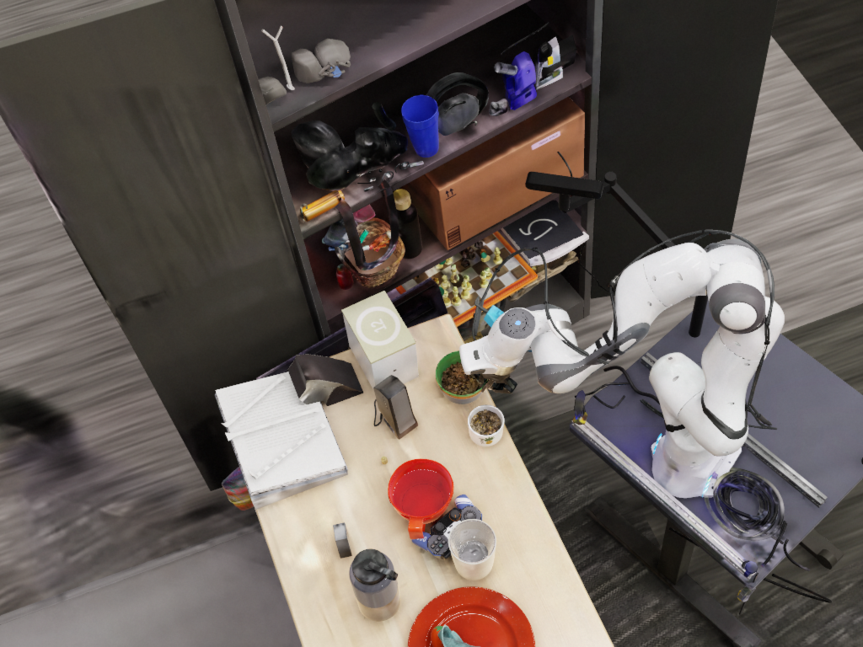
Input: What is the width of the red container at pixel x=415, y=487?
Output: roughly 0.14 m
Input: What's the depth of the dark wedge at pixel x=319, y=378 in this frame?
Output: roughly 2.69 m
